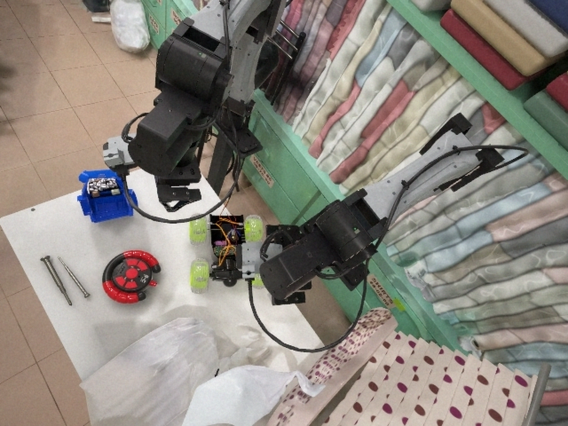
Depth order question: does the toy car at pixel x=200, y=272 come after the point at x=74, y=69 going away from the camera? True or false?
False.
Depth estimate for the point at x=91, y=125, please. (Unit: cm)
182 centimeters.
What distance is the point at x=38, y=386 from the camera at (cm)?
121 centimeters.
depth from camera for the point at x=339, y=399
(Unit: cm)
157 centimeters.
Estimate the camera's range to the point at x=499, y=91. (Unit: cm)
84 centimeters.
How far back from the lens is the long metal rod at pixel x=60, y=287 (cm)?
55 centimeters.
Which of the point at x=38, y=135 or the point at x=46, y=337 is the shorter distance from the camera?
The point at x=46, y=337.
